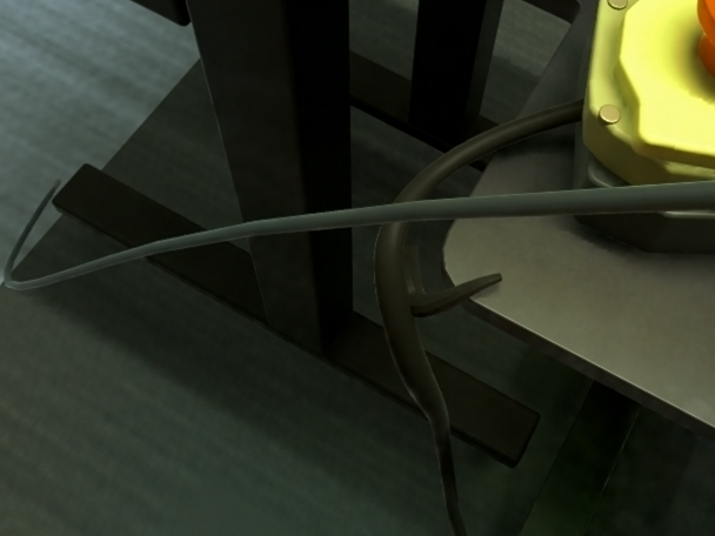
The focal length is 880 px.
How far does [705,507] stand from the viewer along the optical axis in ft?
3.598

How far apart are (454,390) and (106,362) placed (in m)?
0.452

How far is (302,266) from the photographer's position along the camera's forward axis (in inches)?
33.30

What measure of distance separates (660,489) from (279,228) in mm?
978

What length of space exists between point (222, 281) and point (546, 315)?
0.845 meters

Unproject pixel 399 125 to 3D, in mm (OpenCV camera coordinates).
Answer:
(59, -200, 1222)

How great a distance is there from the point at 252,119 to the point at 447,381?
20.44 inches

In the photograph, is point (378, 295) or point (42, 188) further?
point (42, 188)

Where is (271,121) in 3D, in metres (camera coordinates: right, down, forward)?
(-0.061, -0.104, 0.627)

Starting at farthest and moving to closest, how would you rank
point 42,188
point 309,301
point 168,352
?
point 42,188 → point 168,352 → point 309,301

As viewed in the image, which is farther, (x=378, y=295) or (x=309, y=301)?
(x=309, y=301)

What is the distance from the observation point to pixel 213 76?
618 millimetres

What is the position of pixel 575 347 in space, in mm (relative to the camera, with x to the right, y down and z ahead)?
(74, 27, 296)

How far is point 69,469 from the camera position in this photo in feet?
3.693

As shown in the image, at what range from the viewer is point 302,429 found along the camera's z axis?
114.2cm

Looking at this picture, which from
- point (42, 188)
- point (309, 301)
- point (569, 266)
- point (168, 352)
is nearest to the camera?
point (569, 266)

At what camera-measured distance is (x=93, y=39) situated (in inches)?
54.58

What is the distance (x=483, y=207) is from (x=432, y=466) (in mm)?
980

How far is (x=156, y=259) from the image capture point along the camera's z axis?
3.699ft

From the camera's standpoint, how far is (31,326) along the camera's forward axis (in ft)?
3.934

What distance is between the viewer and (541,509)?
1003mm

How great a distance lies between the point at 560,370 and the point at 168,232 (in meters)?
0.540
